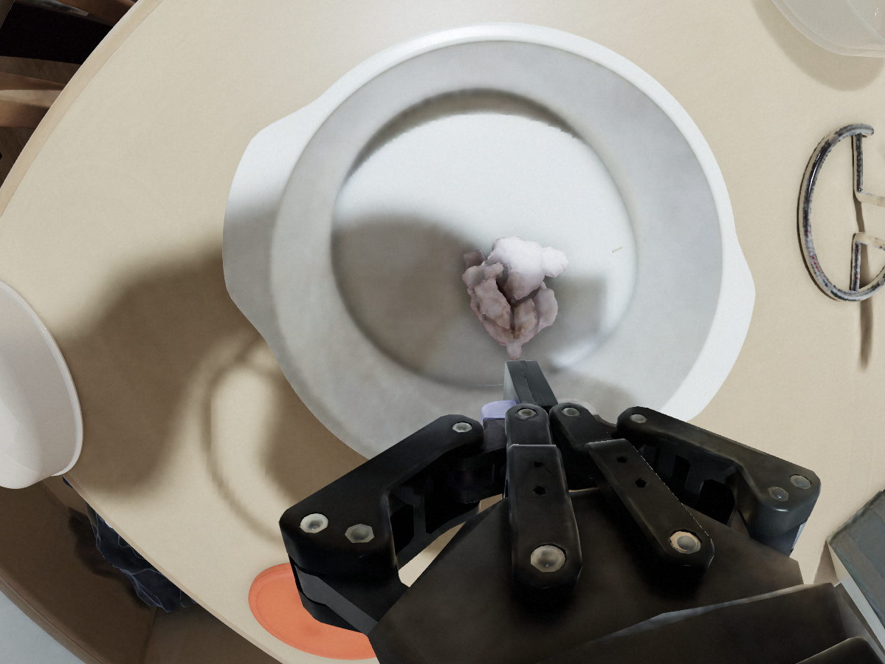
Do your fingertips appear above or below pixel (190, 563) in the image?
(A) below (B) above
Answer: B
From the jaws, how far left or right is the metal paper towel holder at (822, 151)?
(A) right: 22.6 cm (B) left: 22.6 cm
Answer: A
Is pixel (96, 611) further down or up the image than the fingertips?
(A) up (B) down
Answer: B
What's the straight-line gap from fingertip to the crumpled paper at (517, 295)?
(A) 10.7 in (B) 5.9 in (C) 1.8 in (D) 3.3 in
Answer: D
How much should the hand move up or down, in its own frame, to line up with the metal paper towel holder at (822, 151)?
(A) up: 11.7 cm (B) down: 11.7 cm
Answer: A
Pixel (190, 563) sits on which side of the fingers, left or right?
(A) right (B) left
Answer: B
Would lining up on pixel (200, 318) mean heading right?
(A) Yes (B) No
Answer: B
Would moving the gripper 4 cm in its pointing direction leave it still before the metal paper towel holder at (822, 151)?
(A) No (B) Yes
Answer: B
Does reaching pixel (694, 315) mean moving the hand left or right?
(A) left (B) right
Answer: B
